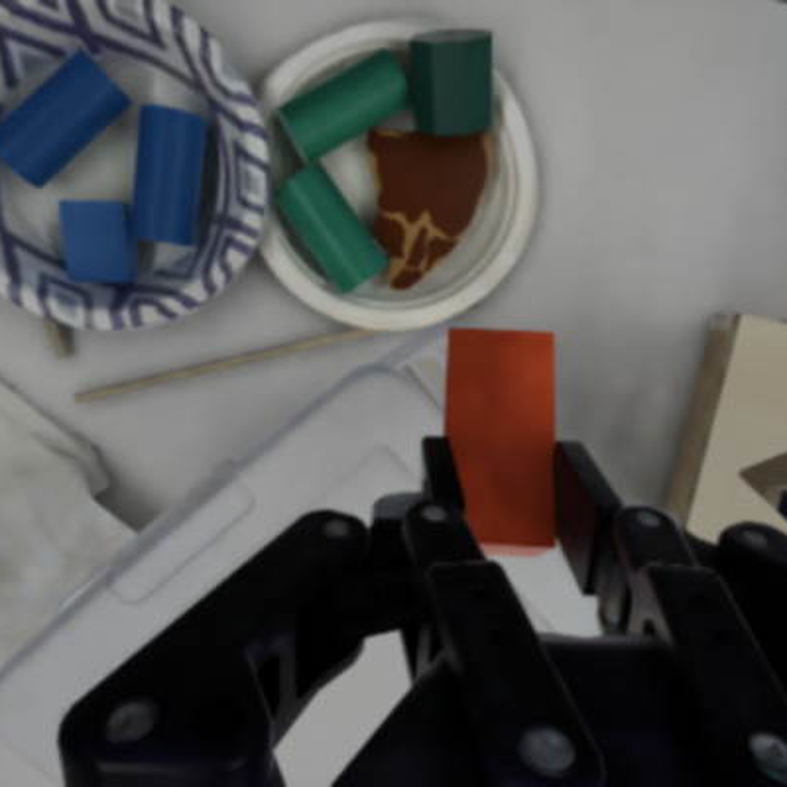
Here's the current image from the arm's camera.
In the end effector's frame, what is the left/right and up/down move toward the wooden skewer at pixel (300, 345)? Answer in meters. left by 0.075 meters, down by 0.019 meters
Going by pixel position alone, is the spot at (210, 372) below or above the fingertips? above
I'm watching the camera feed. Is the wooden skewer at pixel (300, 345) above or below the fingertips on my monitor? above
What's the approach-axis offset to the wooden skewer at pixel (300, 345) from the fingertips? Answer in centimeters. about 18.8 centimeters
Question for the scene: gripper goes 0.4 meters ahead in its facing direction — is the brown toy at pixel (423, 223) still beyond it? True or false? false
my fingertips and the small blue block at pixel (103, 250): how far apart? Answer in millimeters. about 240 millimeters
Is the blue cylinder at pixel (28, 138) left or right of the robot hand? left
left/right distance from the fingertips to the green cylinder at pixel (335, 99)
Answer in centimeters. left by 5.1 centimeters
